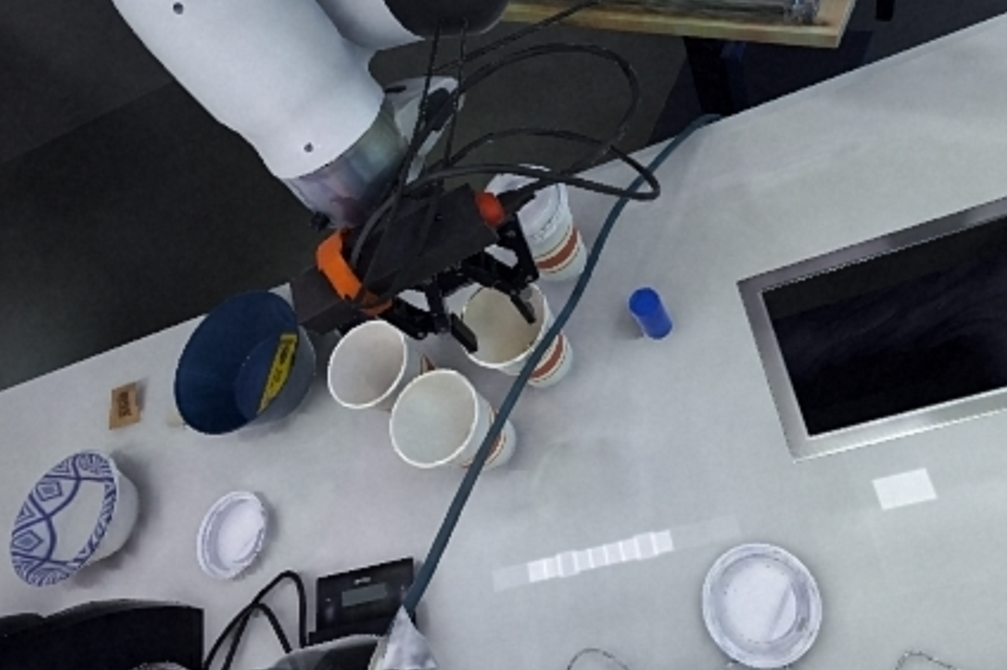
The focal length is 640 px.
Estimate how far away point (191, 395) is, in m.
0.76
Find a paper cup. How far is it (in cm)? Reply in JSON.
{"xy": [426, 433], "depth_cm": 61.5}
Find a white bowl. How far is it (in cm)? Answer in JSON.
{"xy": [119, 514], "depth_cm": 74.3}
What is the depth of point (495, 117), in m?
2.09
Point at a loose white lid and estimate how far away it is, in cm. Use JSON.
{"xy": [770, 585], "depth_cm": 53.2}
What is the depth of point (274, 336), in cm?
81.3
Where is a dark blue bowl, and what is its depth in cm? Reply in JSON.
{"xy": [207, 397], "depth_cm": 77.0}
